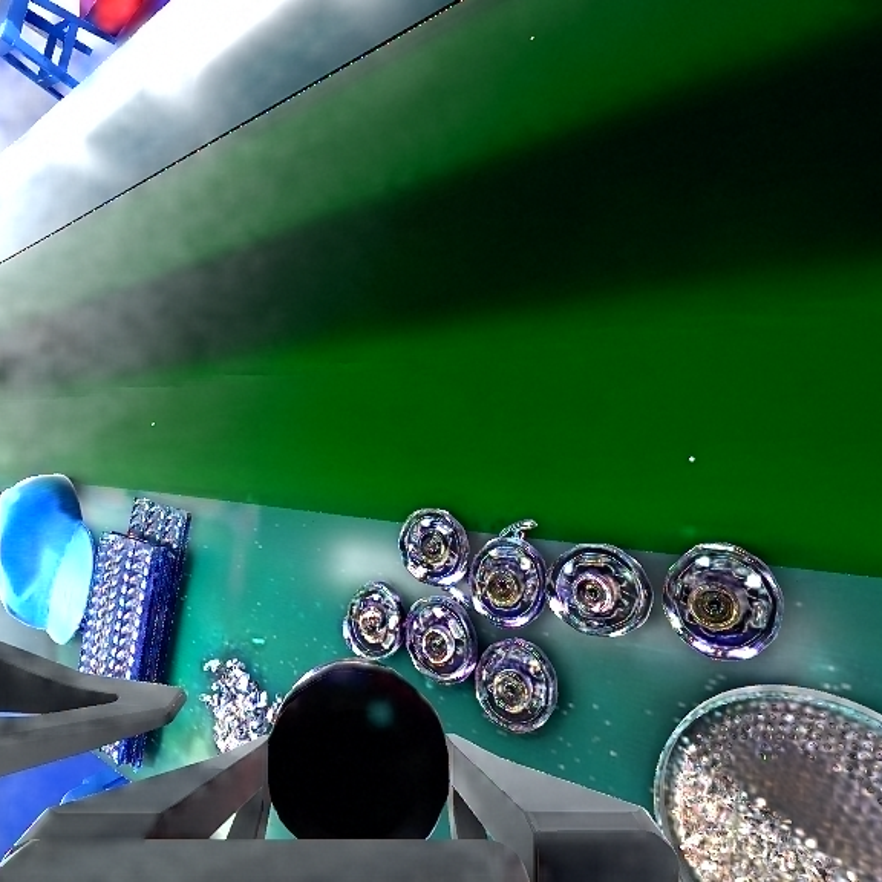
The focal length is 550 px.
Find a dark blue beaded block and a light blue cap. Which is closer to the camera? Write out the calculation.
Dark blue beaded block: pixel (111, 623), depth: about 55.9 cm
Light blue cap: pixel (49, 542), depth: about 66.5 cm
Comparison: 55.9 < 66.5
Answer: dark blue beaded block
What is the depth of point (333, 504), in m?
0.438
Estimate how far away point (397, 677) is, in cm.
14.1
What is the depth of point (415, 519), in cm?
37.8
